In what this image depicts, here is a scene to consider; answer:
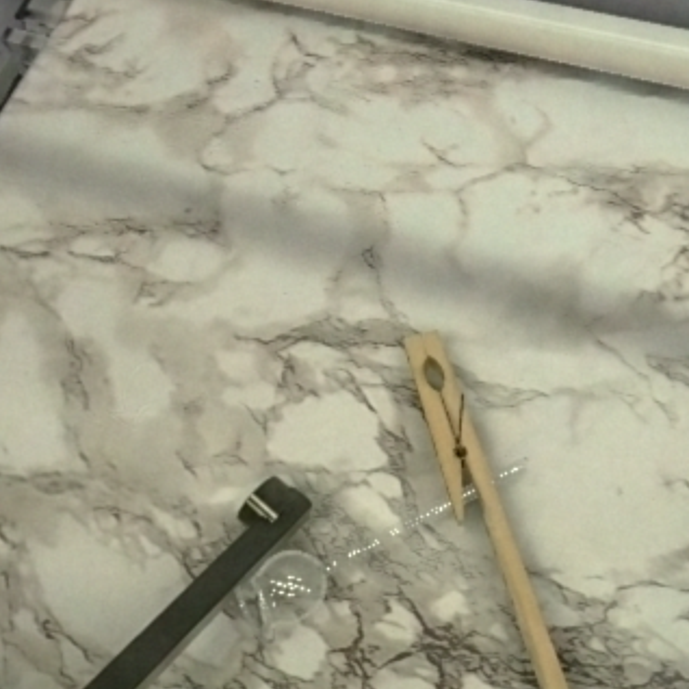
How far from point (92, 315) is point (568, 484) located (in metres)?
0.26

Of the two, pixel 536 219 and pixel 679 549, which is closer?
pixel 679 549

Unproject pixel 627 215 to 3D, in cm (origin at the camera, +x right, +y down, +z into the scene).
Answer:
(14.7, -6.5, 29.7)

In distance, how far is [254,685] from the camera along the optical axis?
260mm

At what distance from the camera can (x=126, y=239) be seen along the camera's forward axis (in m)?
0.36

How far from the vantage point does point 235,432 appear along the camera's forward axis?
30.6 cm

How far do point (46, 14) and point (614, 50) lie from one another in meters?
0.37

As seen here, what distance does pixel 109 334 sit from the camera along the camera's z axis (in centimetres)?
34.3

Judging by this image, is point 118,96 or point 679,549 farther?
point 118,96

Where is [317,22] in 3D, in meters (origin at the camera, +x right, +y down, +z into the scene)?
(-0.010, -0.188, 0.389)

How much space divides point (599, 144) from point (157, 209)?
24.3 centimetres

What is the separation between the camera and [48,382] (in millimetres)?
341

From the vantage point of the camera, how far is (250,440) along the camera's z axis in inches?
11.89

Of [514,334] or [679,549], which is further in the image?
[514,334]

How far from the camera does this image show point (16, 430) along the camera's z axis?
335mm

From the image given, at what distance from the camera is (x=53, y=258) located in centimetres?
36.9

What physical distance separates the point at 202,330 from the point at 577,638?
0.23 metres
